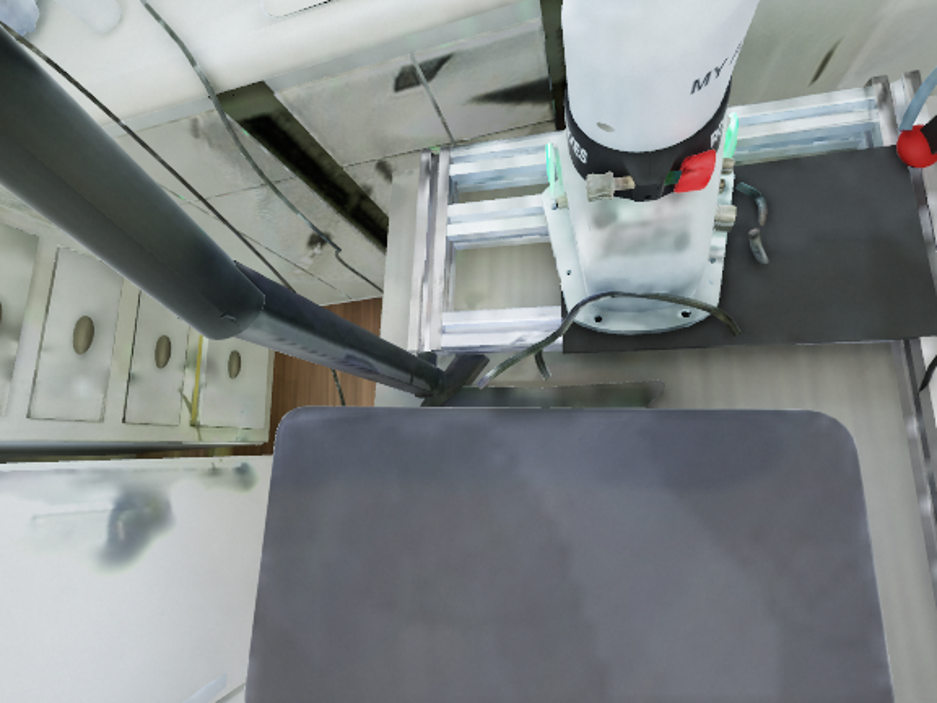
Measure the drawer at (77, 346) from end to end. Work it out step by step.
Actual size ~ 34.0 cm
Edge pixels: (64, 419), (93, 259)
Size in the image = sqrt((93 - 64)**2 + (419 - 259)**2) = 163 px
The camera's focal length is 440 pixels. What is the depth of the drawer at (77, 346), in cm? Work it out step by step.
Depth = focal length * actual size / size in the image = 440 * 34.0 / 163 = 91.8 cm
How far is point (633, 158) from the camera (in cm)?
31.6
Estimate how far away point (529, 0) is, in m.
0.49
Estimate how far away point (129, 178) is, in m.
0.16
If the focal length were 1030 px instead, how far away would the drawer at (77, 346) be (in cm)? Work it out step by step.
Depth = focal length * actual size / size in the image = 1030 * 34.0 / 163 = 214.8 cm
